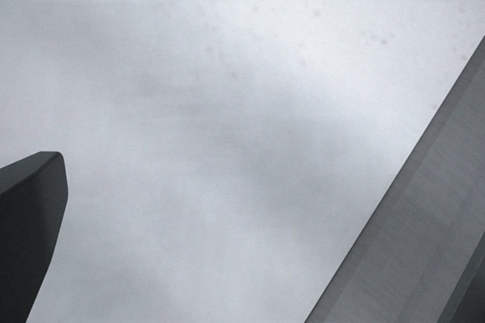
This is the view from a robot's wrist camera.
Is the gripper to the left of the spot at pixel (449, 200) in the image?
=> Yes
Which ways, and how much each, should the gripper shift so its fingertips land on the spot at pixel (433, 222)? Roughly is fine.
=> 7 cm to the right, 8 cm down, 11 cm forward
Identify whether the spot at pixel (319, 281) is left or right of the gripper in the image.
=> Right
If the gripper moves 20 cm in the direction it points, is it still short of the spot at pixel (449, 200), or not?
=> No
From the fingertips, how far forward (along the gripper axis) is the spot at pixel (319, 281)? Roughly is fine.
=> 8 cm
